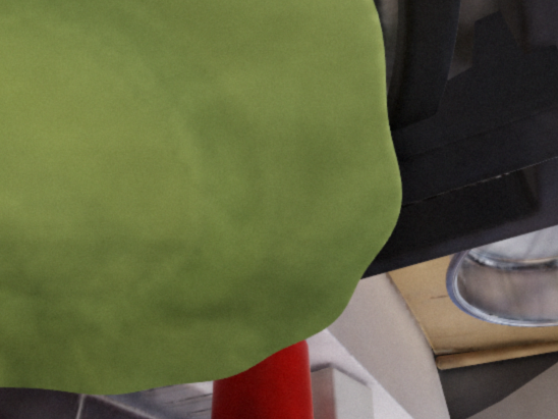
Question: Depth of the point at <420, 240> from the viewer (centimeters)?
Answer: 9.1 centimeters.

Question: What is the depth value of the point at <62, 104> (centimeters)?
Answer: Its depth is about 5.0 centimeters.

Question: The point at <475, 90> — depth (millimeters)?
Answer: Looks like 60 millimeters.

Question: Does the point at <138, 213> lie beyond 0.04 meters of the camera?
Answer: yep

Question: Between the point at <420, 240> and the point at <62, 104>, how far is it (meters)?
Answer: Around 0.067 meters, point to point.

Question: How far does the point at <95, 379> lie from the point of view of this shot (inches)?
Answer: Depth: 3.4 inches.

